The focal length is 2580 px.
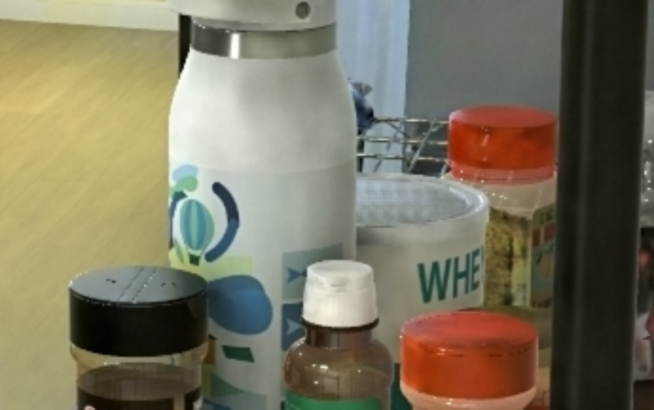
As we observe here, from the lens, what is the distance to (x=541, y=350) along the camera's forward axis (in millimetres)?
1058

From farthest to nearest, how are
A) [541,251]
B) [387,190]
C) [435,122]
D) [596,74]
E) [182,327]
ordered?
[435,122] → [541,251] → [387,190] → [182,327] → [596,74]

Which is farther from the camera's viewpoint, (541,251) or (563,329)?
(541,251)

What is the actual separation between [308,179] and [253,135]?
0.029m

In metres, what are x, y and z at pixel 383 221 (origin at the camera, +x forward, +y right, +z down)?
(1.111, 0.024, 0.007)

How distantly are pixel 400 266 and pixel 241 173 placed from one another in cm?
10.9

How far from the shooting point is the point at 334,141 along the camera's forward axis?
1033mm

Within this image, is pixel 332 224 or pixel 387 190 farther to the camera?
pixel 387 190

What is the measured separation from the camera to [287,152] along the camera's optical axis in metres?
1.022

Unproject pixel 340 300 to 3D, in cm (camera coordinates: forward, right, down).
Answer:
(100.3, 0.5, 3.7)

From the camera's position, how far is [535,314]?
3.652 ft

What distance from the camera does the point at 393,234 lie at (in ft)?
3.592

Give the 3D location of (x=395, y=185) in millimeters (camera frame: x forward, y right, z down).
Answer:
(1176, 31, -9)

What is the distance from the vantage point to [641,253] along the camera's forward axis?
1.333 m

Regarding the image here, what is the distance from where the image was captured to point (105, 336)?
3.250ft

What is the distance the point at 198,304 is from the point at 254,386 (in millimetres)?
57

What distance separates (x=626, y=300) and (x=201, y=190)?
0.702 ft

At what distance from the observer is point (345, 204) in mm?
1046

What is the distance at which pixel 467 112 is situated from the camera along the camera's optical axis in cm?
129.3

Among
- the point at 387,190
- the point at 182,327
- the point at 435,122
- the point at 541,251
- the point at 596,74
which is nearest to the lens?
the point at 596,74

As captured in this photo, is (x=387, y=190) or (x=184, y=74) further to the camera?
(x=387, y=190)

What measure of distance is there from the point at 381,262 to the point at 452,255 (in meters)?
0.033

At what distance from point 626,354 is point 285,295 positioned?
187 mm
